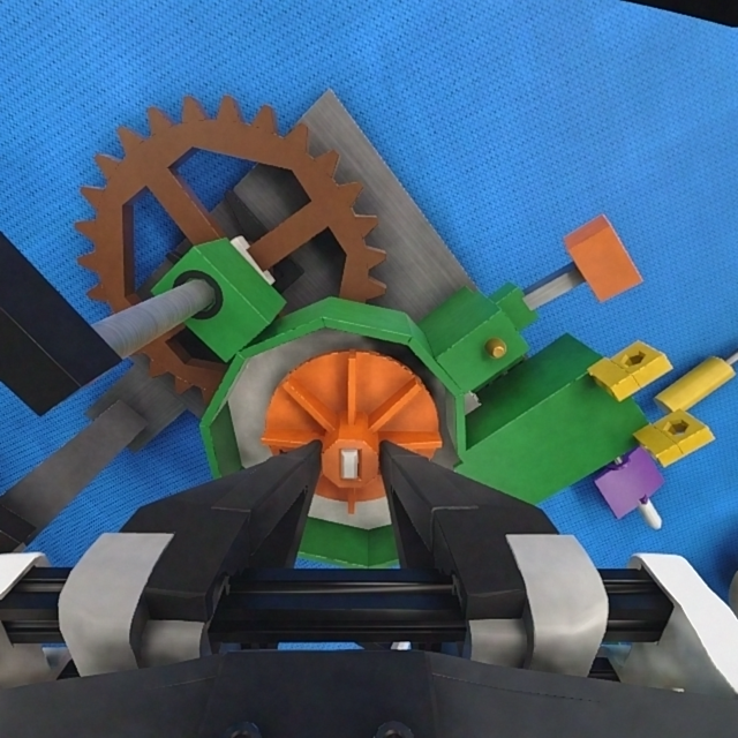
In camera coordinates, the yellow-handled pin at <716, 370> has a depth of 21 cm.
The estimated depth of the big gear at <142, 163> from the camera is 16 cm.
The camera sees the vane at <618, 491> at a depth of 24 cm.
